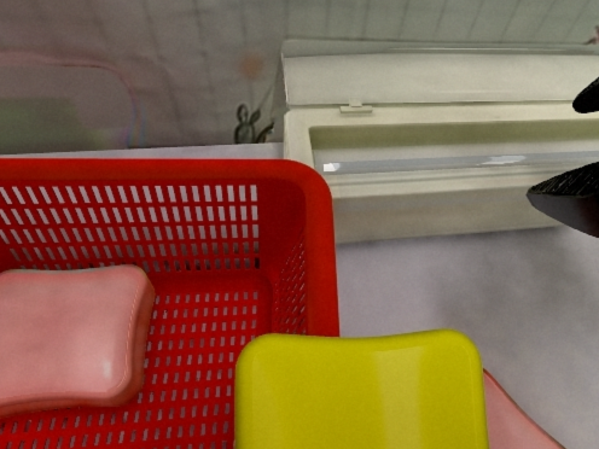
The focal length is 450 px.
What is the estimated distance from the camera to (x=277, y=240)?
1.054ft

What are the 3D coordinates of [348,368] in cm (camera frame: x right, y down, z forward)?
(1.8, 5.1, 15.7)

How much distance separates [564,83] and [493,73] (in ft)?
0.234

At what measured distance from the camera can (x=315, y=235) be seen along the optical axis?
0.262 metres

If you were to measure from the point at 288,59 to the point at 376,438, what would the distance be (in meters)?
0.331

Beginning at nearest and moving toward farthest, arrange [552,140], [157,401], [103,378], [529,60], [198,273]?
1. [103,378]
2. [157,401]
3. [198,273]
4. [552,140]
5. [529,60]

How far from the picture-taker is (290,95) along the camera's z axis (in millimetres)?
373

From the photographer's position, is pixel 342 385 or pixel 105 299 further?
pixel 105 299

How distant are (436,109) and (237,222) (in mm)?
194

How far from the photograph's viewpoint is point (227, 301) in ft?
1.137

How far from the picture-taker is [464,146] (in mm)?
362

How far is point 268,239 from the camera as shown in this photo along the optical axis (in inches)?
12.77

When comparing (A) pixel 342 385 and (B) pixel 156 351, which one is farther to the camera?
(B) pixel 156 351

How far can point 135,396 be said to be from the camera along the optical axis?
1.001 feet

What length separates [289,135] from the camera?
34.6cm

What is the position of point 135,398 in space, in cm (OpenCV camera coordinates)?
(-10.6, 11.5, 31.0)
